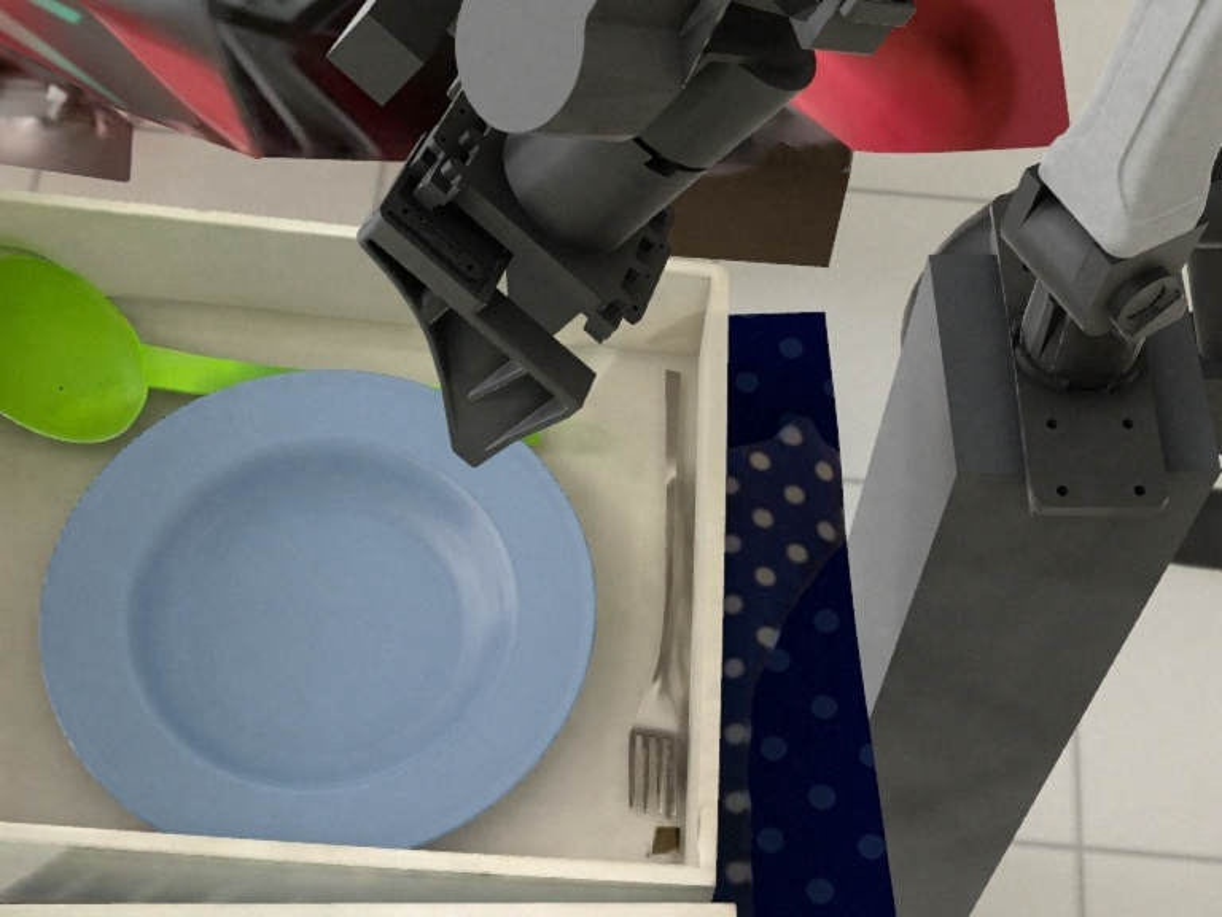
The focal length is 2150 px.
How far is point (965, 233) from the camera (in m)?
1.81
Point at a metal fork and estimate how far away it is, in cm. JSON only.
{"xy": [651, 715], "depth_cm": 102.7}
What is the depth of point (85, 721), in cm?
98.1
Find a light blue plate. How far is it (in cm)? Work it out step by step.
Pixel: (303, 699)
Opposite edges: (43, 587), (596, 624)
Size in the image = sqrt((596 - 43)^2 + (624 - 587)^2) = 554 px
Physical size ≈ 26.2 cm
Depth = focal length * physical size / size in the image = 2150 * 26.2 / 554 = 101.7 cm
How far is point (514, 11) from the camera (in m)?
0.66
